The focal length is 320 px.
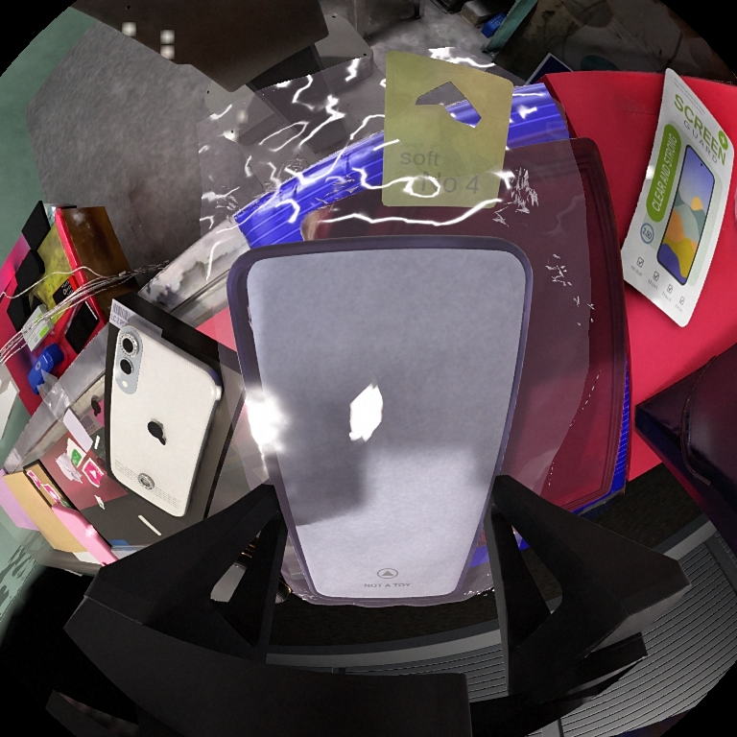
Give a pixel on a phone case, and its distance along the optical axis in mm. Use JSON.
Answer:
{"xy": [371, 273], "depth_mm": 70}

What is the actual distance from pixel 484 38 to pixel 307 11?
1175 millimetres

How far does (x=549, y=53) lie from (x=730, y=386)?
1.566ft

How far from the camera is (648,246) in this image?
127 millimetres

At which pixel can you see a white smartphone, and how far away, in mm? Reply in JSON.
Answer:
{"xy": [176, 388], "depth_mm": 156}

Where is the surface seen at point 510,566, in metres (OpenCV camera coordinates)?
(0.044, 0.062, 0.081)

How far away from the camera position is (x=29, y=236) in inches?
20.04

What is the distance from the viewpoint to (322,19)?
23.2 cm

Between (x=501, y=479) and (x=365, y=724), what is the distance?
0.257 ft

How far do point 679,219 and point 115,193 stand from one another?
1822mm

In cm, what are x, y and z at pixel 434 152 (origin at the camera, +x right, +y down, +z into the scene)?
(1.5, -4.9, 6.1)

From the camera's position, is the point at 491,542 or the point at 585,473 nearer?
the point at 491,542

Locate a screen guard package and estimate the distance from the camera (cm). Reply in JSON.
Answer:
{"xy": [682, 194], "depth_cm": 10.9}

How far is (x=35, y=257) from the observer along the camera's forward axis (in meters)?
0.529

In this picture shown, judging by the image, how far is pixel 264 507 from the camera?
8.7cm

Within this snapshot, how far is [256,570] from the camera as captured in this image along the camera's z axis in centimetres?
8.7

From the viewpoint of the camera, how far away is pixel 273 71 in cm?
32.3

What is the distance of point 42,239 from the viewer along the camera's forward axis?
52.1 centimetres

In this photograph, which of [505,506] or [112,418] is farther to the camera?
[112,418]
